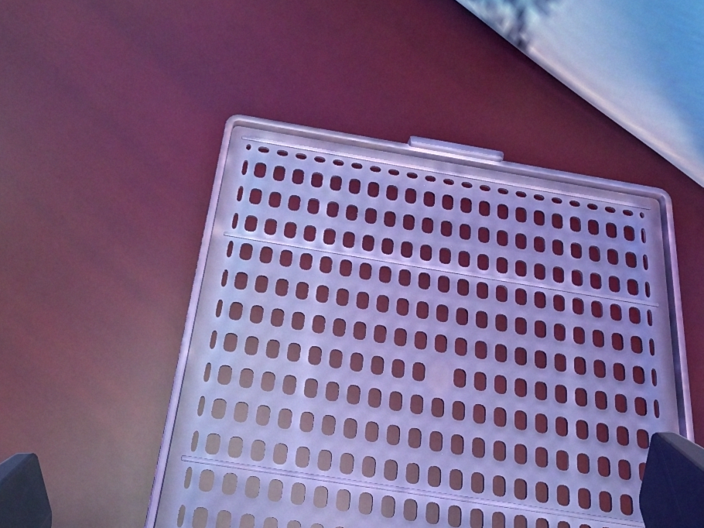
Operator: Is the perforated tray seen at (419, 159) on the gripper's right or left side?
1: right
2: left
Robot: 1
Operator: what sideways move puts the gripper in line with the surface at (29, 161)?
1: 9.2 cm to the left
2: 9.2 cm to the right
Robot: 1
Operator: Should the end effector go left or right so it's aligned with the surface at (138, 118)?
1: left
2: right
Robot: 1
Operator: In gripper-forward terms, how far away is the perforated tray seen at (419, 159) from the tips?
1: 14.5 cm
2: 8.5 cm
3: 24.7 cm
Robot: 1
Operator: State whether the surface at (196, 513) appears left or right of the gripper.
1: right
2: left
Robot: 2
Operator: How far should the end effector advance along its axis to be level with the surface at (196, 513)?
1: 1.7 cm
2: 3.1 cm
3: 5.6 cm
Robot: 3
